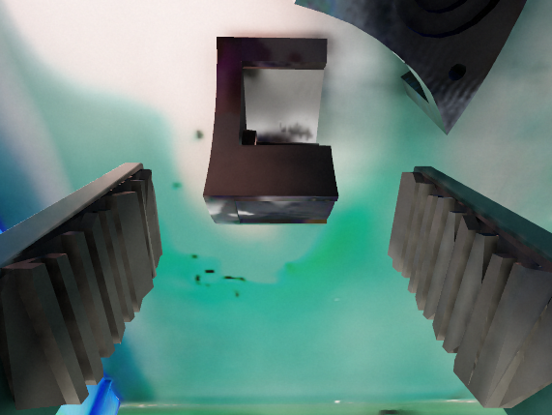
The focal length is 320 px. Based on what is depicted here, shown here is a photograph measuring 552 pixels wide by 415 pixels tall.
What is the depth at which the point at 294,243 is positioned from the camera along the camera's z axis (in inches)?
7.51

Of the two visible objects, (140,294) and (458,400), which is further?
(458,400)

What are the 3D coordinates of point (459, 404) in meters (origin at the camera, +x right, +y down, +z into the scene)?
(0.198, 0.212, 0.340)

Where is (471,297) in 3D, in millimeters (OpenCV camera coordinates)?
(30, 14, 49)

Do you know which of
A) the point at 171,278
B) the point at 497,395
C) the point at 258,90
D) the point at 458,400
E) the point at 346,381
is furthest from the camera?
the point at 458,400

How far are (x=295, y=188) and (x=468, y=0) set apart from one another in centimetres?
6.8

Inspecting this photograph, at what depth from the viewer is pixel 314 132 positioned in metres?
0.144

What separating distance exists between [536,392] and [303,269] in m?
0.166

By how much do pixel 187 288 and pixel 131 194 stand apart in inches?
6.63

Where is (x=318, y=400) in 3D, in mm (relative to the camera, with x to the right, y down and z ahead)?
(44, 198, 326)

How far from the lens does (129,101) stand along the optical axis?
0.139m

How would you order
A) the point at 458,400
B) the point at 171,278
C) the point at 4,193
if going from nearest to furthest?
the point at 4,193, the point at 171,278, the point at 458,400

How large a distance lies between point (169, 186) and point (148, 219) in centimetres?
9.9

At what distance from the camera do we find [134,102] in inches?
5.48

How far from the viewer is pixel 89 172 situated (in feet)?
0.527

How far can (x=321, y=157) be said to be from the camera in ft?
0.350

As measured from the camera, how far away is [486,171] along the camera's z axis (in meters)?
0.161

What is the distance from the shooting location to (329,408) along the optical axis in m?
0.343

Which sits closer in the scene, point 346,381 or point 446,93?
point 446,93

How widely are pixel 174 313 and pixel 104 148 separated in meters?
0.133

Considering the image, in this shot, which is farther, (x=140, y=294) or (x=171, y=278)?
(x=171, y=278)

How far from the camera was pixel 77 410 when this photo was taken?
252mm
